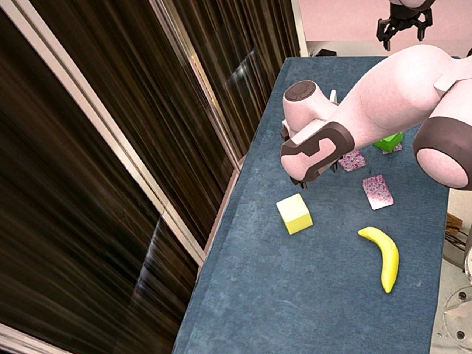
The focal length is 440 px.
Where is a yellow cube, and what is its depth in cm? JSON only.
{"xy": [294, 205], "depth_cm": 118.7}
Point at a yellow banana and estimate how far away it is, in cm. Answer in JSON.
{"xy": [391, 269], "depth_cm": 105.0}
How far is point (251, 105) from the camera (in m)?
2.087
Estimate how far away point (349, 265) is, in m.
1.123
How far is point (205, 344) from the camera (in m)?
1.110
